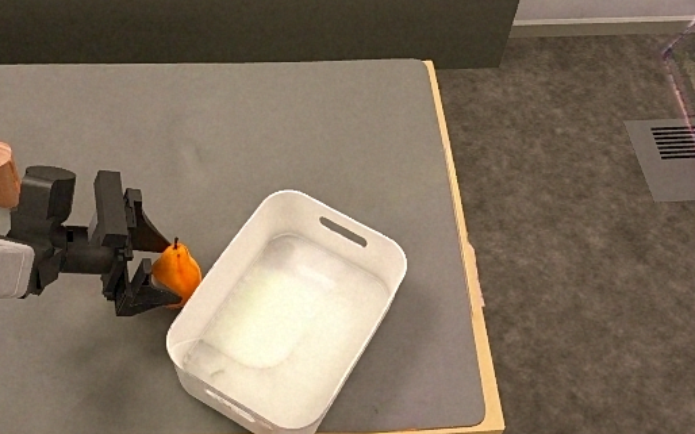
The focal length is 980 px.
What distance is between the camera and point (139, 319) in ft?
4.18

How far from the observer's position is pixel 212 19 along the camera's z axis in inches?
93.25

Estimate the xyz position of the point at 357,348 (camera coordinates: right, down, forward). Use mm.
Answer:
(13, 170, 1279)

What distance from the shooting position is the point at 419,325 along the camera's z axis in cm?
130.9

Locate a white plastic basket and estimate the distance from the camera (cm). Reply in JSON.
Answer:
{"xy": [268, 368], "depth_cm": 125.2}

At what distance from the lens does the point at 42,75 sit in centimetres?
149.2

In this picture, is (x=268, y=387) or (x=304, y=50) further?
(x=304, y=50)

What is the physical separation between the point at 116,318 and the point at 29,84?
434 mm

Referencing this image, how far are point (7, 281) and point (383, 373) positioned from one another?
0.49 metres

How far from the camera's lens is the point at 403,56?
8.396 feet

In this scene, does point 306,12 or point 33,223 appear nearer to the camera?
point 33,223

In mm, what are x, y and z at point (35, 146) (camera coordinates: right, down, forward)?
(-454, -102, 1416)

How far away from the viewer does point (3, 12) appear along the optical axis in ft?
7.45

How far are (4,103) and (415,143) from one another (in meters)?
0.62

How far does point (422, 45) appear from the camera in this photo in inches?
99.74

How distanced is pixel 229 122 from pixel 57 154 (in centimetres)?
25.6

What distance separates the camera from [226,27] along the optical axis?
239.7 cm

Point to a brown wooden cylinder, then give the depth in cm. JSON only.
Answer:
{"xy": [2, 184], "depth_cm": 130.7}

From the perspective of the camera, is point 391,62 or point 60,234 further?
point 391,62
